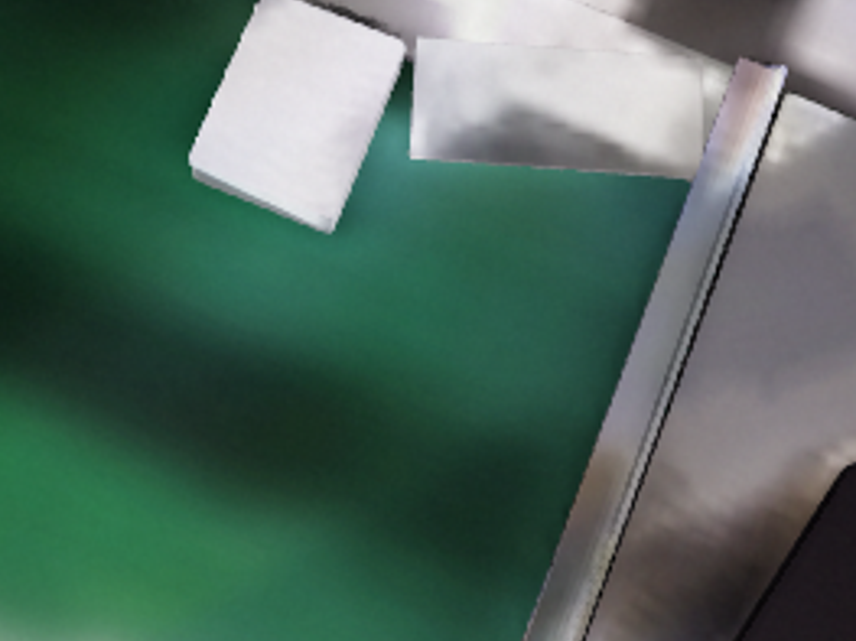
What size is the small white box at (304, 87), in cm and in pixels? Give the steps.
Actual size: about 9.8 cm
Edge pixels: (256, 204), (334, 16)
Size in the image = sqrt((334 - 256)^2 + (204 - 16)^2) = 204 px
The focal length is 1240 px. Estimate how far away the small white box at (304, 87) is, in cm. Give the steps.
Depth = focal length * actual size / size in the image = 1240 * 9.8 / 204 = 59.6 cm
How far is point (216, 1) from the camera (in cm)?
63.8
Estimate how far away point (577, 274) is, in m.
0.612
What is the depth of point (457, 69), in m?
0.622
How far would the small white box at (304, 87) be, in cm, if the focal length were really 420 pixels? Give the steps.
Depth = focal length * actual size / size in the image = 420 * 9.8 / 204 = 20.2 cm
